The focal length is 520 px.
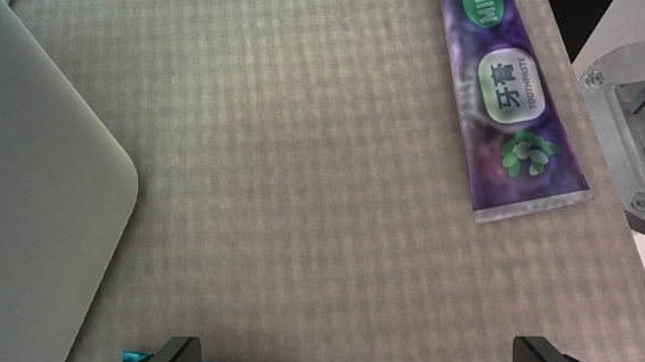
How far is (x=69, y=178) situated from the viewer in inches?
7.44

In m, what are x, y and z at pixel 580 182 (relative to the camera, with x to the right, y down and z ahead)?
(0.118, 0.001, 0.239)

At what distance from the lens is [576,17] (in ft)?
2.04

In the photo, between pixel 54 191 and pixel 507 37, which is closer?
pixel 54 191

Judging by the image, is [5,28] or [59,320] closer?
[5,28]

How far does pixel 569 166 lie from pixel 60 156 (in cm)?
21.2

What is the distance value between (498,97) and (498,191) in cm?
4.3

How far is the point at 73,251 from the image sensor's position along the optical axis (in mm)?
202

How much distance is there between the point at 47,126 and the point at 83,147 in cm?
2.2

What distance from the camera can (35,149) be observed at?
6.61 inches

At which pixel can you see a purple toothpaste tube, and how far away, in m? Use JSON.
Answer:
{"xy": [523, 136], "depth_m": 0.239}

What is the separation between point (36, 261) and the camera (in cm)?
18.2

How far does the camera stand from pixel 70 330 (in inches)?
8.42

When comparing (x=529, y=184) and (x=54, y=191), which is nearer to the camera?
(x=54, y=191)

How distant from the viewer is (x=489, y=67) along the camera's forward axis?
0.799ft

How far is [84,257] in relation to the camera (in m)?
0.21

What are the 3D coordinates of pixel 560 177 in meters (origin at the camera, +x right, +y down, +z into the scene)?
(0.109, -0.001, 0.238)
